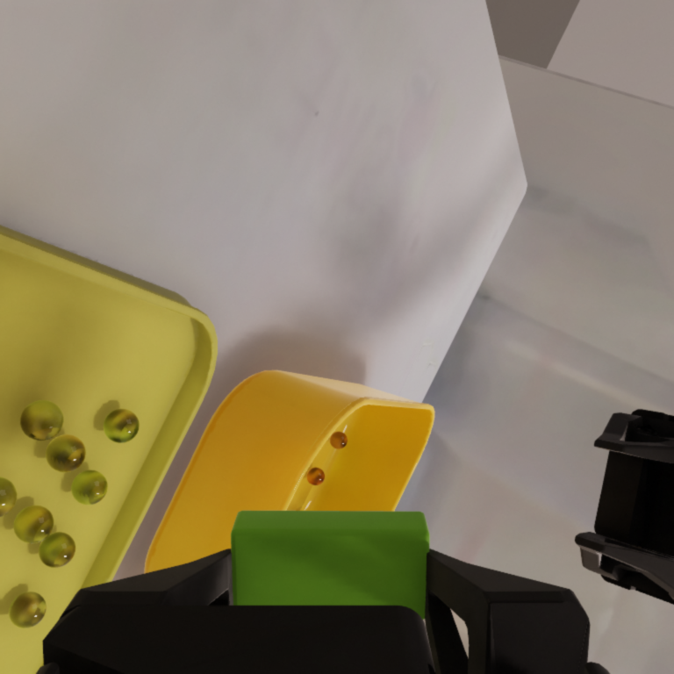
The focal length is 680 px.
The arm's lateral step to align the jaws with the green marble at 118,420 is 3.1 inches left.
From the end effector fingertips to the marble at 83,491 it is 4.0 inches.
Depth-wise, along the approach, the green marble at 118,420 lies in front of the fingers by 1.9 inches.
